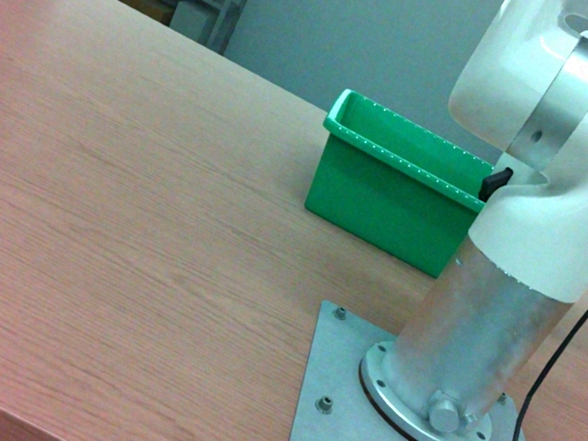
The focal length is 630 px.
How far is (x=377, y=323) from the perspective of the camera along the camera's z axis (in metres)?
0.651

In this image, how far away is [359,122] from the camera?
1.030m

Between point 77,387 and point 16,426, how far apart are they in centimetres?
4.4

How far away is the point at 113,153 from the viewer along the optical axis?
70.6 centimetres

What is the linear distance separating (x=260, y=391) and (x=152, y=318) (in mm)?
101

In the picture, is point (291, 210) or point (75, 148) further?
point (291, 210)

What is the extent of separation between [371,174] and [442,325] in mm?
328

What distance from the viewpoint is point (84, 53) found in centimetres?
96.6

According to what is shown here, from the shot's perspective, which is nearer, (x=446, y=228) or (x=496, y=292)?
(x=496, y=292)

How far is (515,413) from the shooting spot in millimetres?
614

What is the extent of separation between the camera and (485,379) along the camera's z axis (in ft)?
1.589

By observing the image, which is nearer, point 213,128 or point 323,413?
point 323,413

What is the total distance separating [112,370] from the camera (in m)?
0.417

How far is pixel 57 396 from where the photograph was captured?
0.377 metres

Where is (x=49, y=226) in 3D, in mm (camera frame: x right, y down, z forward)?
(-206, 5, 525)

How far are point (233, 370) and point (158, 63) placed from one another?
2.543 ft

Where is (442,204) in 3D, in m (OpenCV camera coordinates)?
(0.185, -0.021, 0.781)
